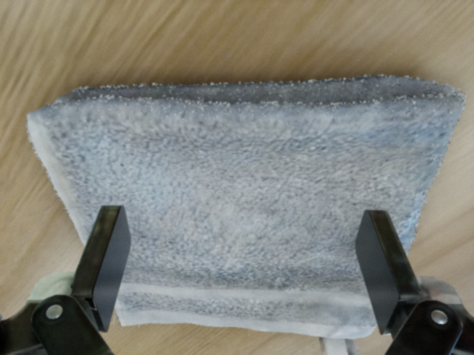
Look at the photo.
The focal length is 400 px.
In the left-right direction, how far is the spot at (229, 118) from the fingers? Left 0.005 metres.
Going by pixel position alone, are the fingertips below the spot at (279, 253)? No.
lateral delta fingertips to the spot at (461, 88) Right 0.096 metres.
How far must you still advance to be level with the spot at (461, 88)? 0.046 metres.
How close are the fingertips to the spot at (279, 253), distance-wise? 0.066 metres.
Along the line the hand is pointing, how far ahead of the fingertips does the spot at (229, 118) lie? 0.018 metres.
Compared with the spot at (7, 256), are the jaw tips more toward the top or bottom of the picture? Top.
